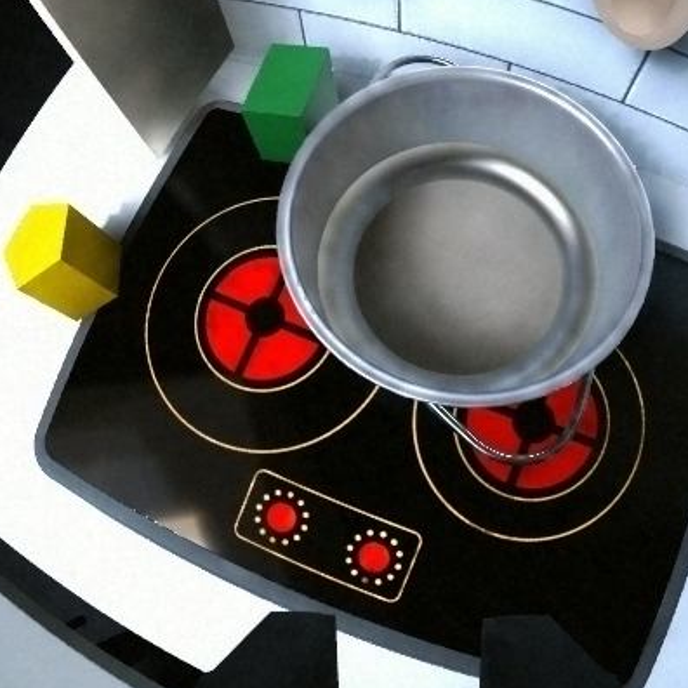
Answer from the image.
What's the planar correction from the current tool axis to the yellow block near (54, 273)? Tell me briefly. Adjust 13.9 cm to the left and 8.6 cm up.
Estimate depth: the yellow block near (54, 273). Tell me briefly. Close to 17.9 cm.
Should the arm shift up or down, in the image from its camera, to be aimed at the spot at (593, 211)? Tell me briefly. Up from the camera's view.
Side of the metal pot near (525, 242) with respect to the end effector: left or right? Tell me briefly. Should be right.
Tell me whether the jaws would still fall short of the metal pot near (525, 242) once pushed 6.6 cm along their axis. yes
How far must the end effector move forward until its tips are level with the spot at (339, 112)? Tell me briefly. Looks like 8.0 cm.
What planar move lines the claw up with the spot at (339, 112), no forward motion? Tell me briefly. Approximately 2.5 cm to the left and 13.9 cm up.
